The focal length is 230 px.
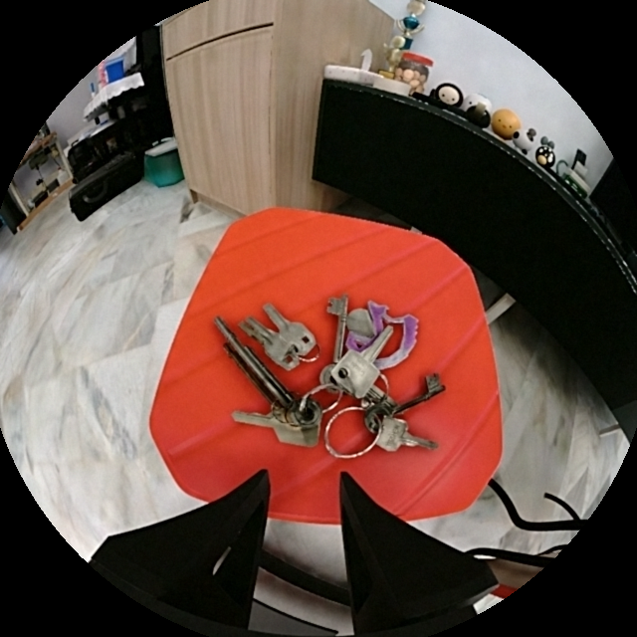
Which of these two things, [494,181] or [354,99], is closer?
[494,181]

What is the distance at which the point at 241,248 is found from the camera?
7.84 inches

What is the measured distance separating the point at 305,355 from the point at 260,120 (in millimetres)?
609

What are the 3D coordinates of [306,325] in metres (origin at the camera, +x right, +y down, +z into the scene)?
(-0.009, 0.005, 0.166)

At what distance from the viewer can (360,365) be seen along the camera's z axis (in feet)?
0.47

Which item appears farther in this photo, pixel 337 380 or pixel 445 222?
pixel 445 222

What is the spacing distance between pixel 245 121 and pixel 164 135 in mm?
1279

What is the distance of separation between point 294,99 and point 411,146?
316 mm

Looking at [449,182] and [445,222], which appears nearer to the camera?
[449,182]

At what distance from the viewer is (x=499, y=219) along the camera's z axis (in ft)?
1.37

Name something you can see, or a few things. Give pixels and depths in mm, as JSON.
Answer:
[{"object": "keys", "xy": [297, 424], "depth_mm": 122}, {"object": "cabinet door", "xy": [205, 108], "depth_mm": 456}]

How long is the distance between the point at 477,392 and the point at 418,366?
60mm

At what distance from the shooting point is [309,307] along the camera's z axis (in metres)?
0.17

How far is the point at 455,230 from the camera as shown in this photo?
0.52 m

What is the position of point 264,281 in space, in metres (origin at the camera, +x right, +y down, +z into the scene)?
(-0.044, -0.030, 0.183)

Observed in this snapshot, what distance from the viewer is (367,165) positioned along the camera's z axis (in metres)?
0.54

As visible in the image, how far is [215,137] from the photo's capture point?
54.0cm

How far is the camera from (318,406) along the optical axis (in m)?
0.13
